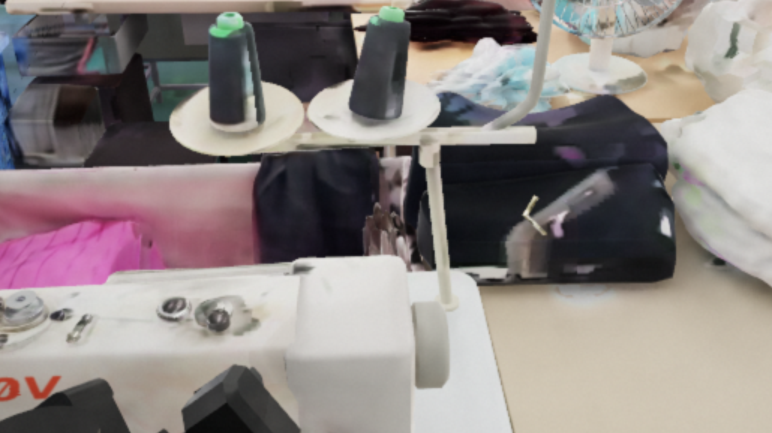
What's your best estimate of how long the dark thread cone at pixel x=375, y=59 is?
roughly 0.120 m
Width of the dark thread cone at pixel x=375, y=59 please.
roughly 0.050 m
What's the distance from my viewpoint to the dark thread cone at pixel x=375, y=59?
roughly 0.786 m
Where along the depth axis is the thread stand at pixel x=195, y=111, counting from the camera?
roughly 0.828 m
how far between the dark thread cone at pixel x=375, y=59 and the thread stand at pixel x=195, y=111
roughly 0.213 m
